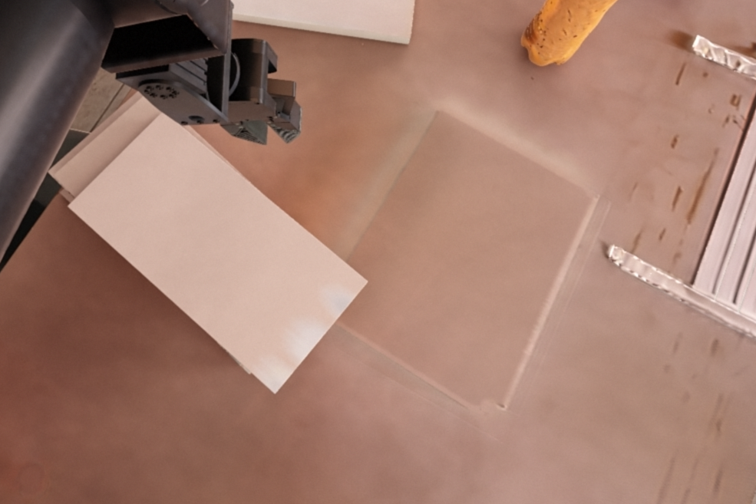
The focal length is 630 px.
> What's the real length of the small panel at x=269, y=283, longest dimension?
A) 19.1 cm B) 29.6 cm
B
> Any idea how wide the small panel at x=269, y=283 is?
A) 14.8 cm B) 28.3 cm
A
